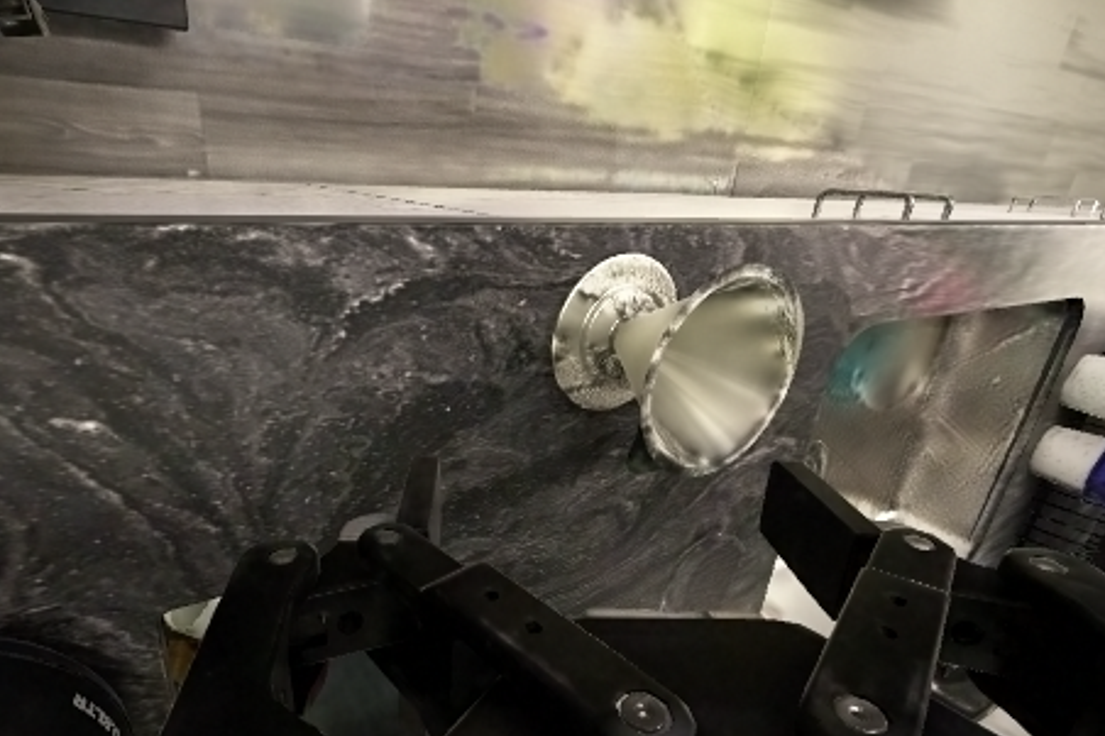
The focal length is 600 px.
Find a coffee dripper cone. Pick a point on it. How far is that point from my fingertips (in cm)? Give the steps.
Where the fingertips would meet: at (594, 469), depth ≈ 17.1 cm
Coffee dripper cone: at (729, 360), depth ≈ 33.2 cm
Forward = object depth − fingertip depth = 33.2 − 17.1 = 16.1 cm
Right of the fingertips ≈ 10.9 cm
Down from the fingertips ≈ -4.8 cm
Total distance = √(forward² + right² + down²) = √(16.1² + 10.9² + (-4.8)²) = 20.0 cm
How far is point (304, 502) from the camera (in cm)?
30.4
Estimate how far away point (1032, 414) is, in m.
0.772
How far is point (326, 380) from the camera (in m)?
0.285
